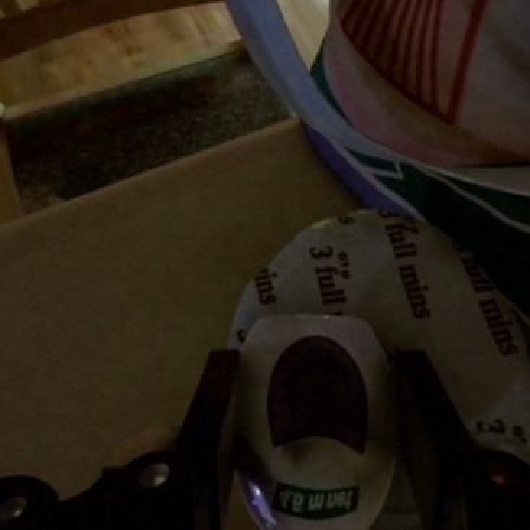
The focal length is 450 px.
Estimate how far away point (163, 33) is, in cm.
134.2
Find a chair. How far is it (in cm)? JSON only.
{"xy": [166, 97], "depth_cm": 67.8}
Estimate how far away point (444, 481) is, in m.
0.07
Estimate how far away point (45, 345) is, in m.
0.21
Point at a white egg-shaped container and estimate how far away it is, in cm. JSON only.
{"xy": [286, 467], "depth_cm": 9.5}
